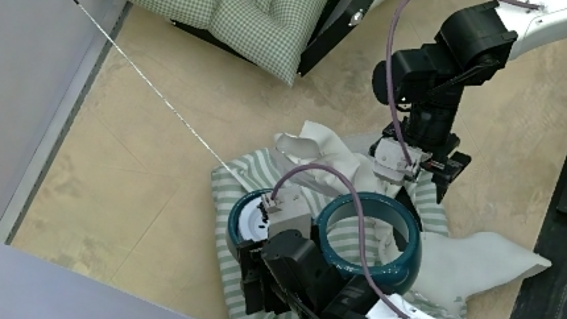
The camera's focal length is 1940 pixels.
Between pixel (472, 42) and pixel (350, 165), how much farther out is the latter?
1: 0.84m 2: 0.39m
2
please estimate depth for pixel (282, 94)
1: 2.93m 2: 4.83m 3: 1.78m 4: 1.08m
1
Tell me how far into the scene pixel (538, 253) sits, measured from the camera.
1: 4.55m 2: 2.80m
2
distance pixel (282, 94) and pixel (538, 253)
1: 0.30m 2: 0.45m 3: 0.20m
2
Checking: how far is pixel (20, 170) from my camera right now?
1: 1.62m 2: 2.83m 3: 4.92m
2
